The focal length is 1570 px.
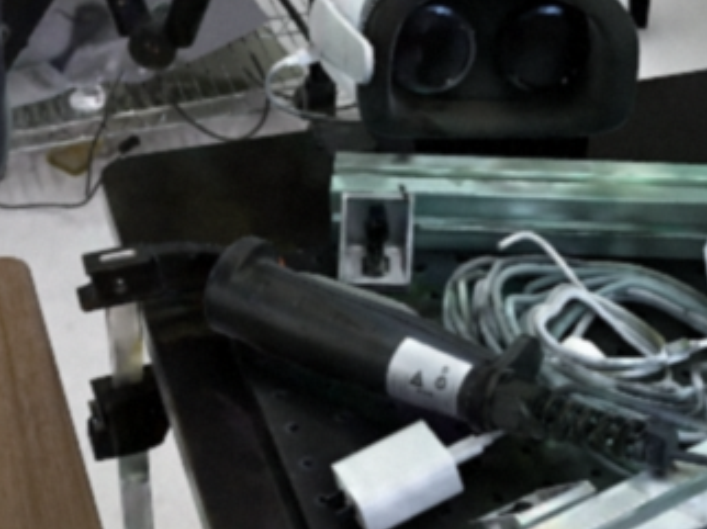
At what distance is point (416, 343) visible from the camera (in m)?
0.751

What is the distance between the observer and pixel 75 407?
1869mm

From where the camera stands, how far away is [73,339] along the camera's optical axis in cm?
196.6

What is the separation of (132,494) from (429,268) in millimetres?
219

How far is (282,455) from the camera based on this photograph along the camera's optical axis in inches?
30.05

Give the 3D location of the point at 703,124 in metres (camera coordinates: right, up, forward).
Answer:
(0.233, 0.093, 1.030)

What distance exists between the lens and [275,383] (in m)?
0.805

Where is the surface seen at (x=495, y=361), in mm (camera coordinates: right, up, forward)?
(66, -45, 735)

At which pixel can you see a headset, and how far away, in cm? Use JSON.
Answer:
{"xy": [438, 75], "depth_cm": 88.2}

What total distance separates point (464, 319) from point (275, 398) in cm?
11.0

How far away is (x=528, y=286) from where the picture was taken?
83.6 cm

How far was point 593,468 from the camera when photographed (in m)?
0.755

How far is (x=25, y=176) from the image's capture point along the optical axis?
7.376ft

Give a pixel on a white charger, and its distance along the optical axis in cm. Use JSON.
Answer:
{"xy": [380, 494], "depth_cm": 70.4}
